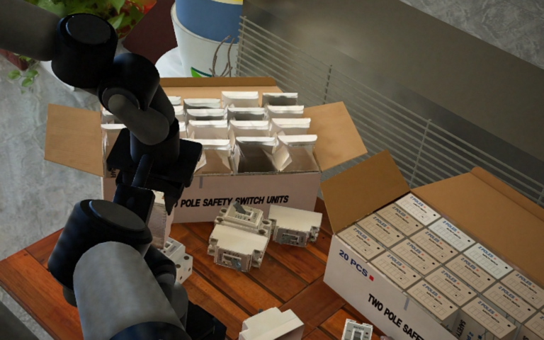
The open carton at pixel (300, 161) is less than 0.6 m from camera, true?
nope
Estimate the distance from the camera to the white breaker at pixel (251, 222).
Roughly 1.126 m.
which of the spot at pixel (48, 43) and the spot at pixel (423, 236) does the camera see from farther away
The more distant is the spot at pixel (423, 236).
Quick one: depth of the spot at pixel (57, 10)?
About 2.242 m.
